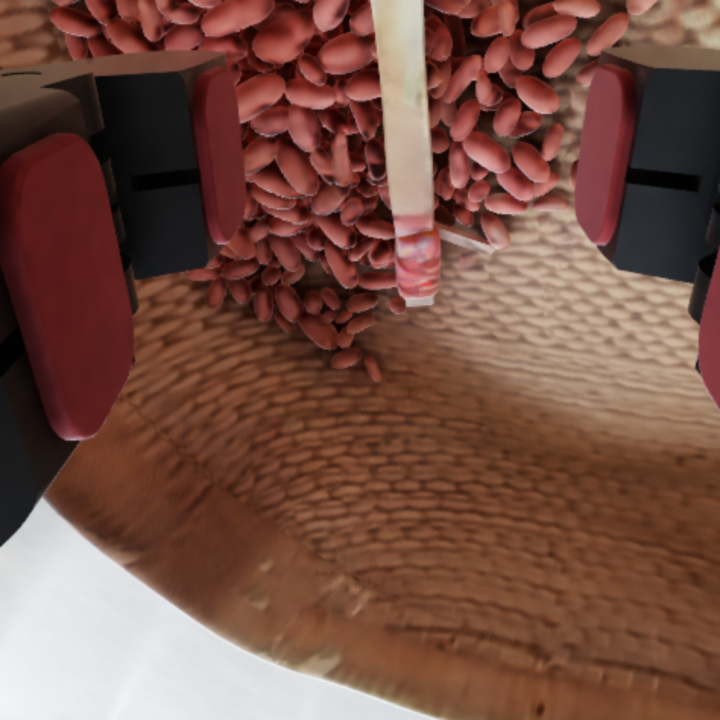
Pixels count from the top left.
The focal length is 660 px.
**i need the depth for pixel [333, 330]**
317 millimetres

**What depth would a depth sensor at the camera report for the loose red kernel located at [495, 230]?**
253 millimetres

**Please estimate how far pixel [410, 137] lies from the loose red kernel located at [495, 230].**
57 millimetres

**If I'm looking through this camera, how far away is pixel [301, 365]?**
332 millimetres

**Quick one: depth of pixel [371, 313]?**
311 millimetres

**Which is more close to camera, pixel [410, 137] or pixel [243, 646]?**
pixel [410, 137]

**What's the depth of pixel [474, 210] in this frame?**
251 millimetres

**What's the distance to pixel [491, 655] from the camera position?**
312 millimetres

